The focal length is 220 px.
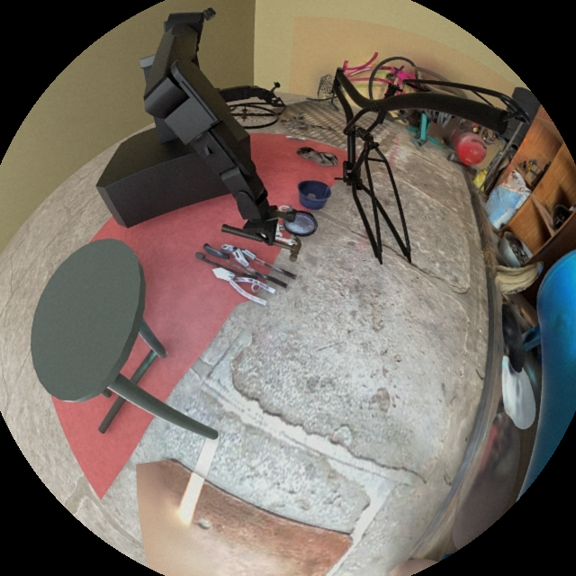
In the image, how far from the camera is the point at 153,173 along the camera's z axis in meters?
0.55

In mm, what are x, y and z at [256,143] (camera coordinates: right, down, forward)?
(-198, -893, 1118)

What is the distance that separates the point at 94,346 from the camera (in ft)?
0.59

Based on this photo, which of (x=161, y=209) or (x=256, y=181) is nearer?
(x=256, y=181)

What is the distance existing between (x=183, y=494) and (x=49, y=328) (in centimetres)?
47.8

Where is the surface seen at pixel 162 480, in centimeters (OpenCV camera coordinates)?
(-31.6, 48.4, 32.1)

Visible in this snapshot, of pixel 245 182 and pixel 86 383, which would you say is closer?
pixel 86 383

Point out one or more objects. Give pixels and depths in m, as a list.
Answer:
- green stool (90, 320): 0.193 m

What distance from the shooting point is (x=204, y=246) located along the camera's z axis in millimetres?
655

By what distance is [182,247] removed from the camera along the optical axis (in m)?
0.68

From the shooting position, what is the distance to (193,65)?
225 millimetres

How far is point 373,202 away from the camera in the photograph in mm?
670

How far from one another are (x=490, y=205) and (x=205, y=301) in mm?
1792

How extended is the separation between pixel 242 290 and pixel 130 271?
1.218ft

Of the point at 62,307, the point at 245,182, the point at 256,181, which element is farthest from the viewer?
the point at 256,181

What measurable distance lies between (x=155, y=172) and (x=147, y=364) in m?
0.60

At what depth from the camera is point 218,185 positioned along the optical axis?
0.71 meters

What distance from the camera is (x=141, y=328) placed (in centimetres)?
37.1
